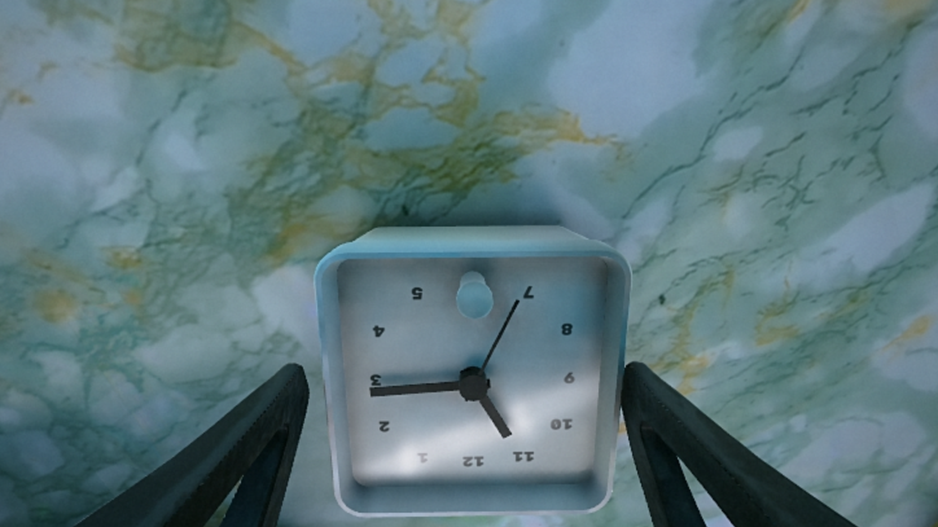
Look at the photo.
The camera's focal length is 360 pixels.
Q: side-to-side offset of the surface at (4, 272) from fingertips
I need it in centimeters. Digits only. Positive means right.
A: -17.1
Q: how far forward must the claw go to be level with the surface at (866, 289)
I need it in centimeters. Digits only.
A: 4.2
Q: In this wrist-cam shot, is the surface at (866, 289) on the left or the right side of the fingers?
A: right
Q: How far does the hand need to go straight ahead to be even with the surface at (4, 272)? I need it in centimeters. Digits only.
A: 4.2
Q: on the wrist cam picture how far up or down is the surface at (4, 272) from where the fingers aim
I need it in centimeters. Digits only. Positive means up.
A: 0.6
